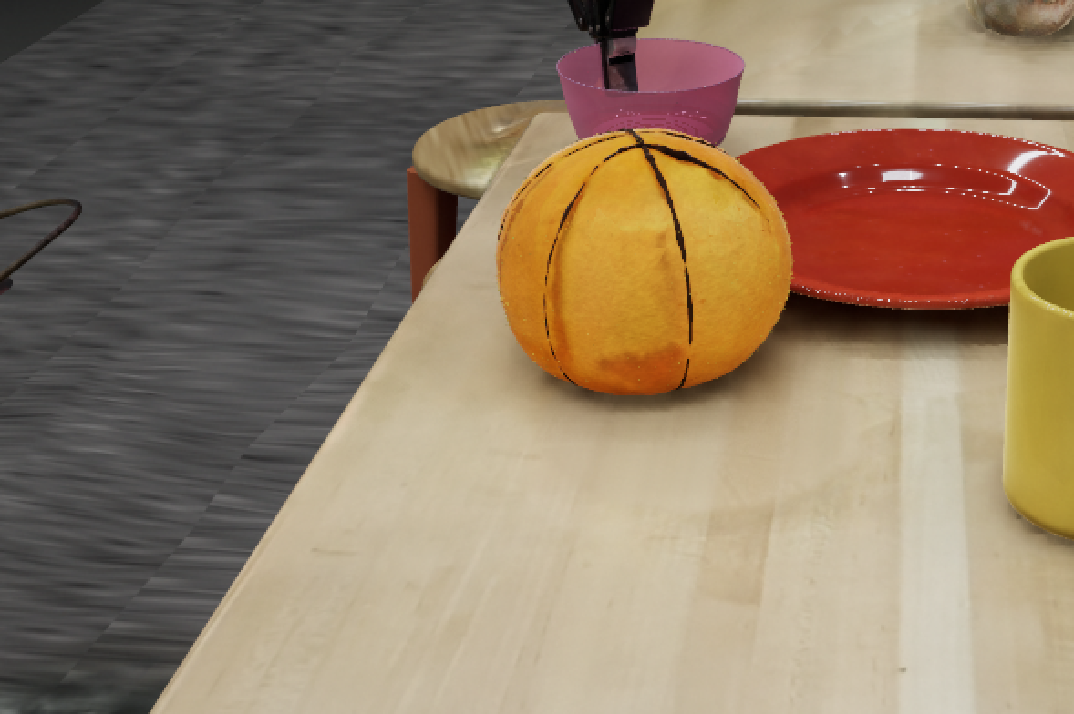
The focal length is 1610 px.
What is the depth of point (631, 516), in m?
0.669
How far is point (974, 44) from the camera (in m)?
1.250
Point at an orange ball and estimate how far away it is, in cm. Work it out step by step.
Position in the image: (628, 219)
Edges: (499, 292), (785, 228)
Size in pixels = sqrt((785 - 499)^2 + (292 - 228)^2) = 293 px
Physical size: about 13.6 cm
Depth = focal length * physical size / size in pixels = 1610 * 13.6 / 293 = 74.7 cm
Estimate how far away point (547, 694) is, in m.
0.568
